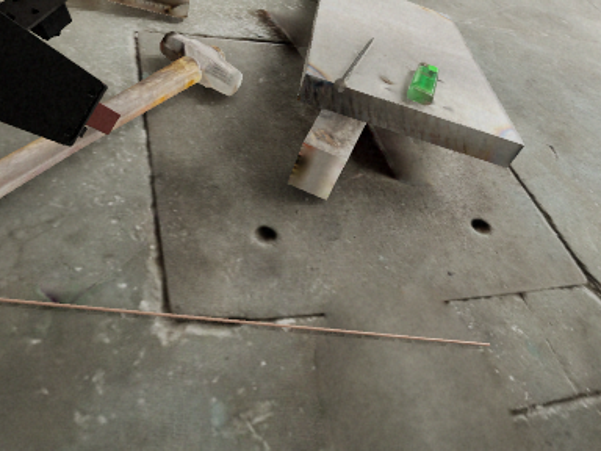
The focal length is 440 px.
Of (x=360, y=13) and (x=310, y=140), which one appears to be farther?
(x=360, y=13)

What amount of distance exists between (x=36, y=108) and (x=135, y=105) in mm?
159

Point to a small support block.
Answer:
(332, 147)

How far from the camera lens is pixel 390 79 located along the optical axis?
418 mm

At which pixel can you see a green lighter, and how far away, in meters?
[424,77], 0.415 meters

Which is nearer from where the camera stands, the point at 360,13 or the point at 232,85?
the point at 232,85

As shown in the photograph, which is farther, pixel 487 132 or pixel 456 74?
pixel 456 74

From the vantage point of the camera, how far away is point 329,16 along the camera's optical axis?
50.6cm

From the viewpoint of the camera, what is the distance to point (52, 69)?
0.212 metres

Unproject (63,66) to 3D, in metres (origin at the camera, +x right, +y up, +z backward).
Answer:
(-0.121, 0.081, -0.217)

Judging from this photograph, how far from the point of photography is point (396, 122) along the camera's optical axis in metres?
0.392

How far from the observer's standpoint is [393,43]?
50.3 cm

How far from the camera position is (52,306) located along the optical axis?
268mm

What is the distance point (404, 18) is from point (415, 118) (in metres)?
0.282

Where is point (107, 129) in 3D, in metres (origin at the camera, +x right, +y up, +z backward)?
(-0.153, 0.076, -0.338)

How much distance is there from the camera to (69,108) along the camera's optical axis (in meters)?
0.237

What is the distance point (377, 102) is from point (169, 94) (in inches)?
7.42

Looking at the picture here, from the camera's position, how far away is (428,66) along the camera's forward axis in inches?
17.43

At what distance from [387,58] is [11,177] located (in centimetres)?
36.0
